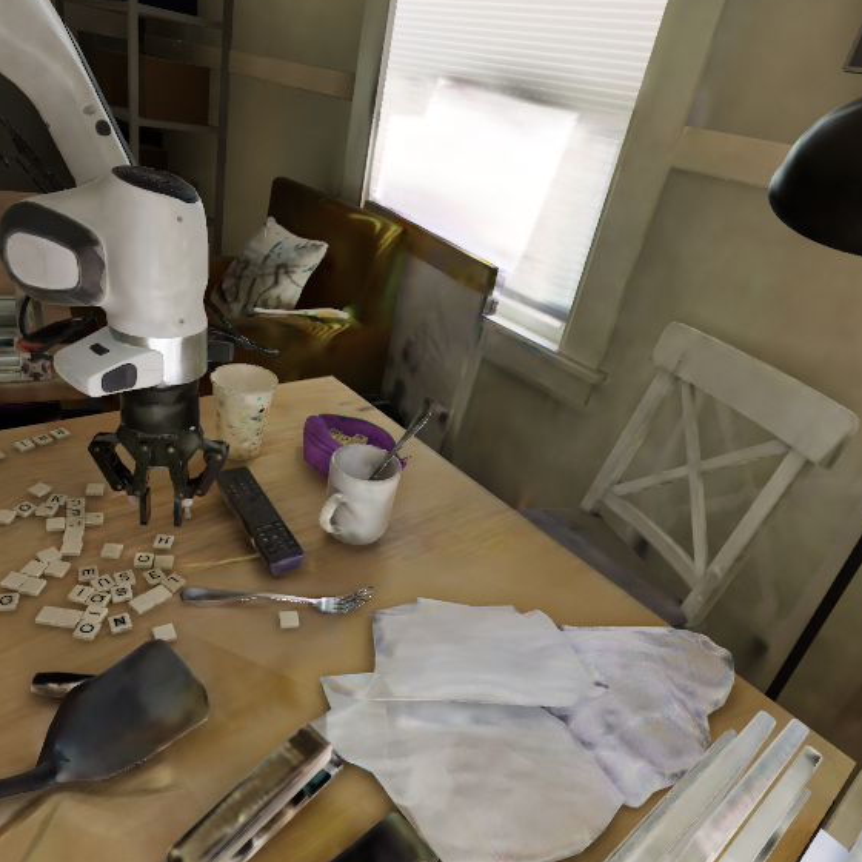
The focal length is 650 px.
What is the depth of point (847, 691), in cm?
137.9
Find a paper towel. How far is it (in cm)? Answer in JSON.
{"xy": [536, 650], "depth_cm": 63.7}
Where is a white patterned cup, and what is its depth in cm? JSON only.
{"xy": [256, 387], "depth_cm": 92.0}
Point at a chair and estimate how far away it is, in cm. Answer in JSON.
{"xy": [725, 377], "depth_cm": 127.6}
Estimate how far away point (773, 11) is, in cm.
126.8
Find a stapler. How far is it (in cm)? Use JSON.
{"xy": [188, 859], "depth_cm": 41.7}
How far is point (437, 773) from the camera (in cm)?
52.0
